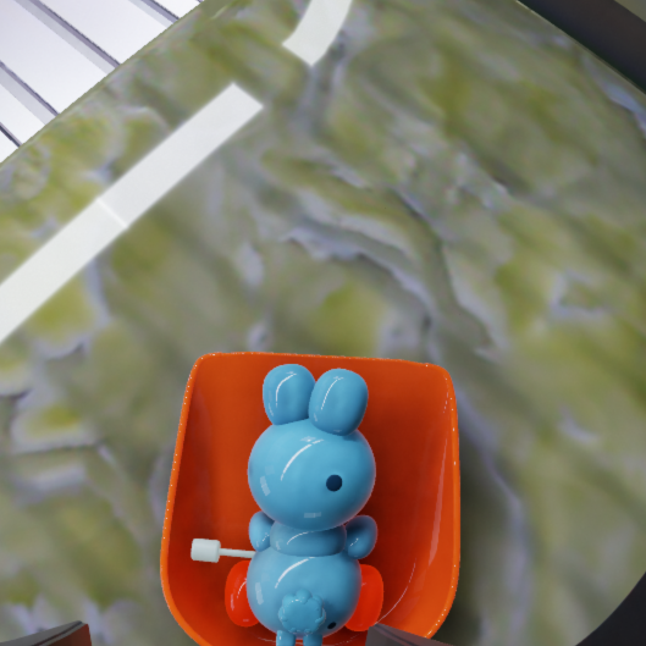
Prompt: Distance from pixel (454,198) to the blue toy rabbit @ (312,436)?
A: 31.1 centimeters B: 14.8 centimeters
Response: B

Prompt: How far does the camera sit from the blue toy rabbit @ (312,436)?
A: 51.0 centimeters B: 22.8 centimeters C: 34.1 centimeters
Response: B

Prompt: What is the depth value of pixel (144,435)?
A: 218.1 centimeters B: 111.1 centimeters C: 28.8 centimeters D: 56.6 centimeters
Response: C

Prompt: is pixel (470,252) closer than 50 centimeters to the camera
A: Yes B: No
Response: A

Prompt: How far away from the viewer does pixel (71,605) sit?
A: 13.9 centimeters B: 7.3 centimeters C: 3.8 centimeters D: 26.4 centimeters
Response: D

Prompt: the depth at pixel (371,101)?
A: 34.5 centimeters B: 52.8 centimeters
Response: A

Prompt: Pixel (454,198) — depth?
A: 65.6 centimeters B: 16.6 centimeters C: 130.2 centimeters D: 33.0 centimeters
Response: D

